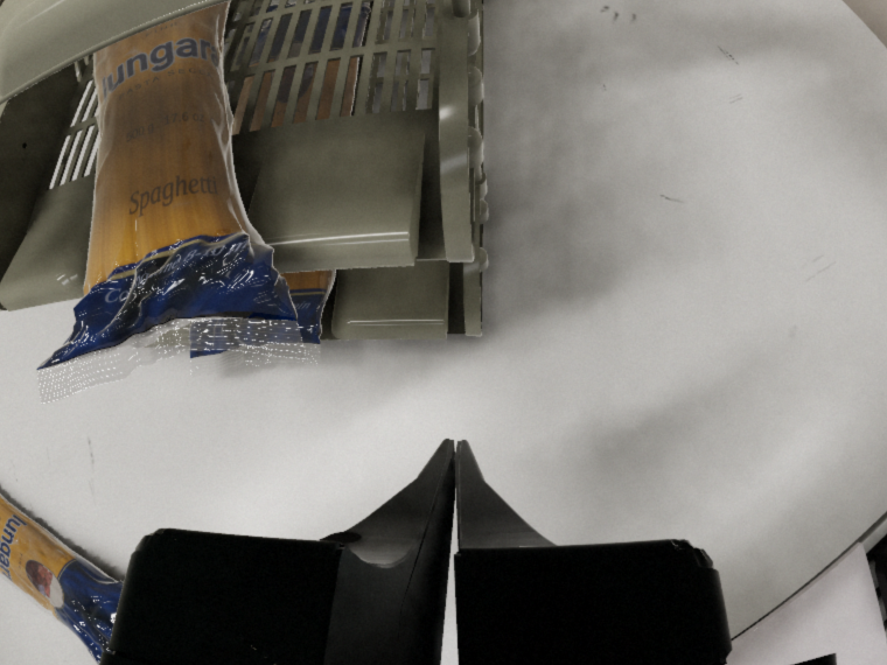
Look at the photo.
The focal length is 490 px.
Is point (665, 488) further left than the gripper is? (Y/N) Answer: N
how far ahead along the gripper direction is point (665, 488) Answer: about 37 millimetres
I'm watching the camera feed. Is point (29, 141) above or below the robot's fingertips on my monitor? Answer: above
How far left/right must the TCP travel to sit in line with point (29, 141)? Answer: left by 226 millimetres
